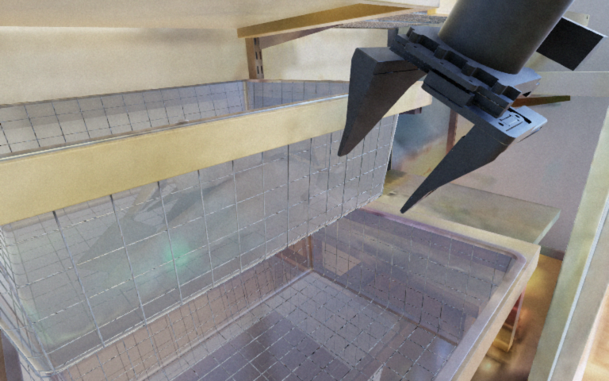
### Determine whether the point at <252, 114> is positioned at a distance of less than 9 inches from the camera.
no

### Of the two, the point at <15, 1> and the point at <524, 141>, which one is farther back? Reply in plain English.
The point at <524, 141> is farther.

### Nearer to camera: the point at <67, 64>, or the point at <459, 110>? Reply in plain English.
The point at <459, 110> is closer to the camera.

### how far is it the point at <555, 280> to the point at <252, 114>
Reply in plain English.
Best guess: 64.8 inches.

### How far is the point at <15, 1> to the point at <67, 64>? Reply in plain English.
10.3 inches or so.

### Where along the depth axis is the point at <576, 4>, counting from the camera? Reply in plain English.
About 49.1 inches.

